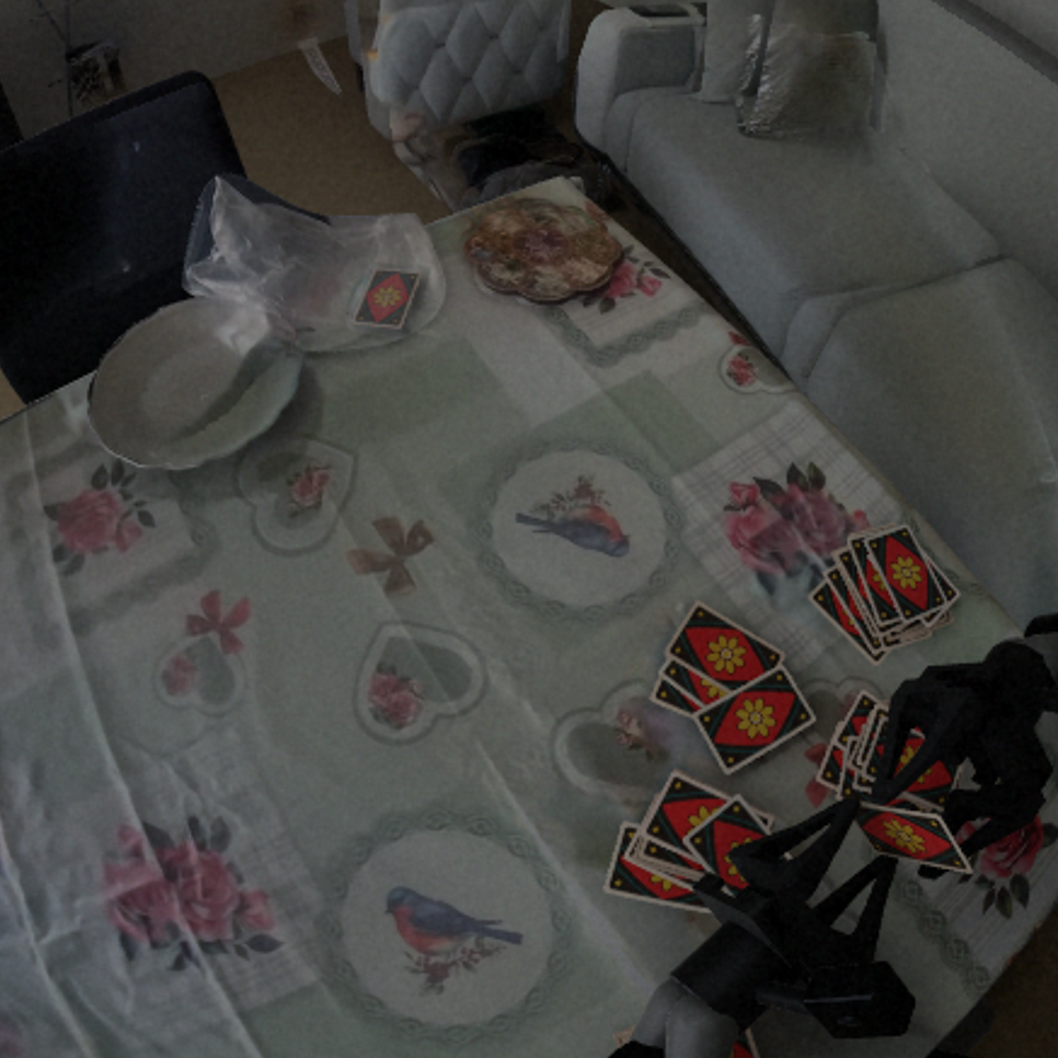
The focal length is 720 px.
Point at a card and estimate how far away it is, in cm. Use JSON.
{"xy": [904, 841], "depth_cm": 32.6}
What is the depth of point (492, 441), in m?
0.64
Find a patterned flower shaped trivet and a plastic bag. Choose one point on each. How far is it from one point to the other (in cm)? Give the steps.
Patterned flower shaped trivet: at (584, 262), depth ~ 77.3 cm
Plastic bag: at (279, 253), depth ~ 68.2 cm
Gap in the image plane ~ 31.4 cm
Depth gap = 77.3 - 68.2 = 9.1 cm
Total distance = sqrt(gap in the image plane**2 + depth gap**2) = sqrt(31.4**2 + 9.1**2) = 32.7 cm
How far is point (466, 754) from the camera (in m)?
0.47
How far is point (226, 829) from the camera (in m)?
0.43
